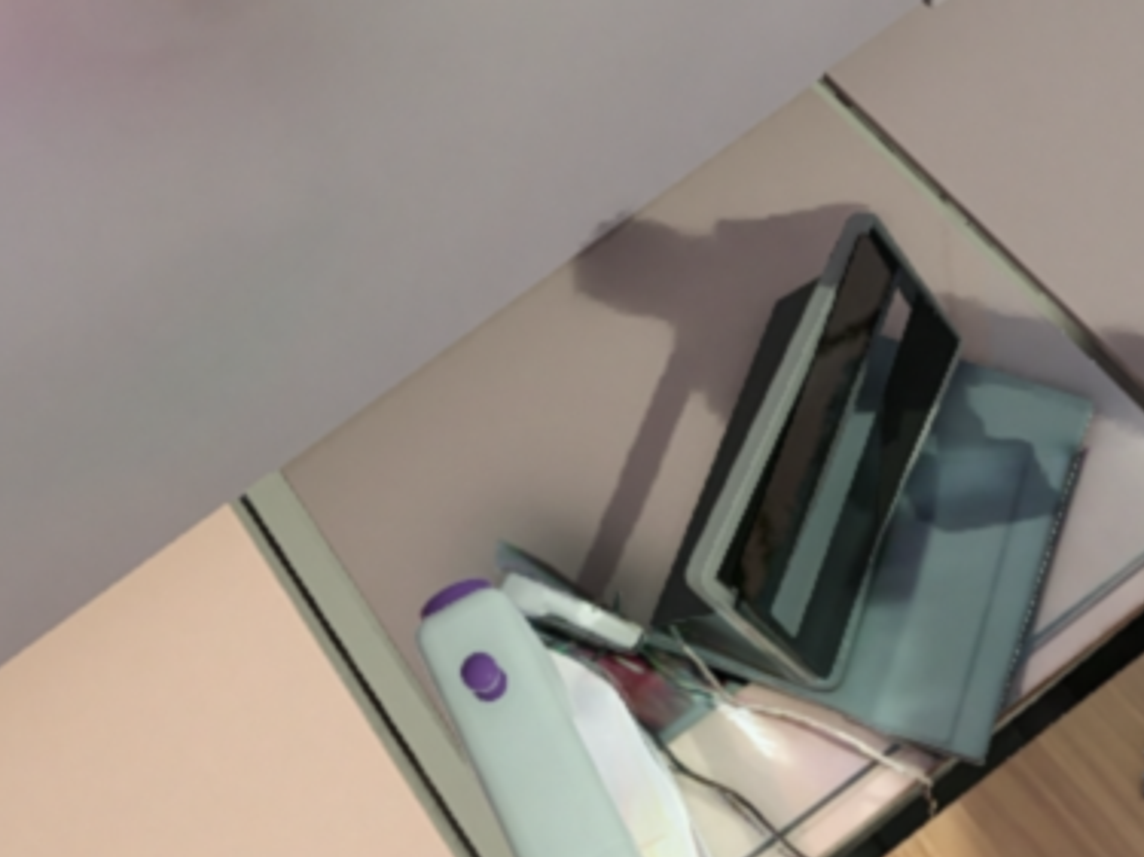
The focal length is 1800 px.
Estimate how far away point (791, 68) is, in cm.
128.6
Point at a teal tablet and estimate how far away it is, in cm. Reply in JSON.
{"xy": [928, 523], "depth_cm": 113.3}
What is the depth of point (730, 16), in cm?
118.8
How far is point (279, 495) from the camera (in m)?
1.264
